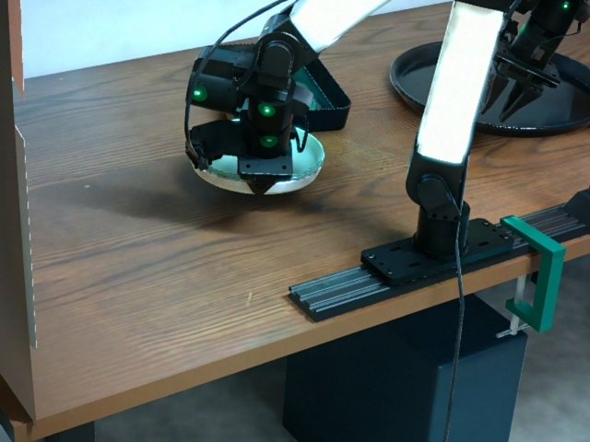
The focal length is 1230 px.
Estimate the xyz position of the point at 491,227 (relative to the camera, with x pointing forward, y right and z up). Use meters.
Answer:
(1.590, 0.254, -0.009)

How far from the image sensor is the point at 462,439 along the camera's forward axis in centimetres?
203.6

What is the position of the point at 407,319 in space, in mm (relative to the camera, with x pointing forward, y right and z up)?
(2022, 185, -163)

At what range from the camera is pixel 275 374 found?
2.563 metres

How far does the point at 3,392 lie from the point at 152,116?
695 millimetres

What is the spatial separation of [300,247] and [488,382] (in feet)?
1.860

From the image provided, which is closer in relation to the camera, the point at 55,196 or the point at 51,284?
the point at 51,284

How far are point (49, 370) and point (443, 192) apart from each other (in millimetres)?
497

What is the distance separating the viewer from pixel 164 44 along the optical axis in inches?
82.83

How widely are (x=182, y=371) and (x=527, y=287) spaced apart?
5.587ft

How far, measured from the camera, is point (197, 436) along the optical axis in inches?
93.58

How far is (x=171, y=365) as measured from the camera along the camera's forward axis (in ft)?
4.440

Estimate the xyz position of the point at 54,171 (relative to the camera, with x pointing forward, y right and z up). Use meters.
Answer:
(1.722, -0.336, 0.069)

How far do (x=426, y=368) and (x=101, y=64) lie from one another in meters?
0.733

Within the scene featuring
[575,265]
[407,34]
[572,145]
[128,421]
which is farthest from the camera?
[575,265]

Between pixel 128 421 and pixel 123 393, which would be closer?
pixel 123 393

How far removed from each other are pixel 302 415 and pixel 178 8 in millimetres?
799

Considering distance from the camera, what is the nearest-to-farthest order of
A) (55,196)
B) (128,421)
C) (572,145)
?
(55,196) → (572,145) → (128,421)

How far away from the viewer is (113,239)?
5.162ft

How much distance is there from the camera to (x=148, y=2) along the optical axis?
2.049 m

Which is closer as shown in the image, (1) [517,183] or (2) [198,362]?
(2) [198,362]

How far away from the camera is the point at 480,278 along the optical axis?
155.9 cm

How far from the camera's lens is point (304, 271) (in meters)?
1.536
